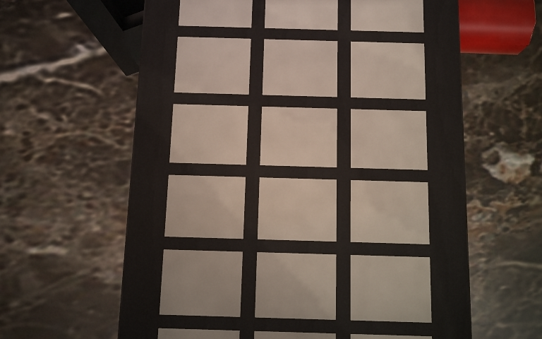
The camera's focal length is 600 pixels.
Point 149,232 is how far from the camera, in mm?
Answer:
approx. 84 mm
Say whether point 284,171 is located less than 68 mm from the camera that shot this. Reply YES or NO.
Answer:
NO
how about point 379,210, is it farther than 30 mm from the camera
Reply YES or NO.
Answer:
YES
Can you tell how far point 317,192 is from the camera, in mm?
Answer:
approx. 86 mm
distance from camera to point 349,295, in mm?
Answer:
approx. 83 mm
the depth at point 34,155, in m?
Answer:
approx. 0.235 m
